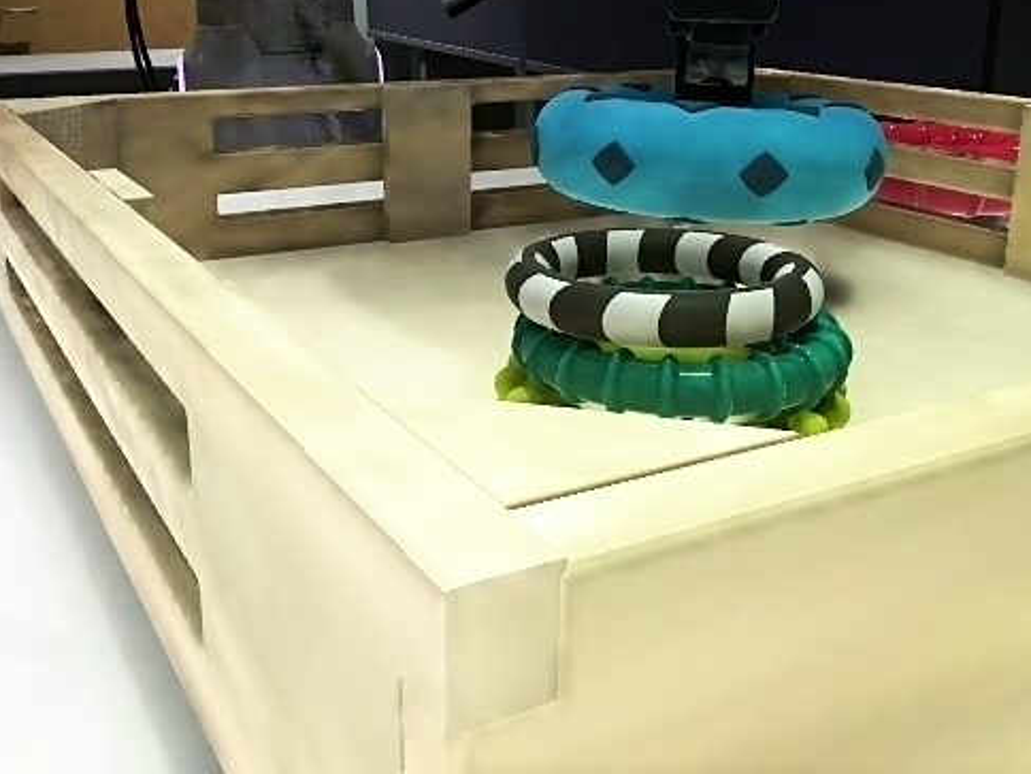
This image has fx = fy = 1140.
physical length of the blue ring at x=765, y=165 - 9.2 cm
the blue ring at x=765, y=165_width - 3.0 cm
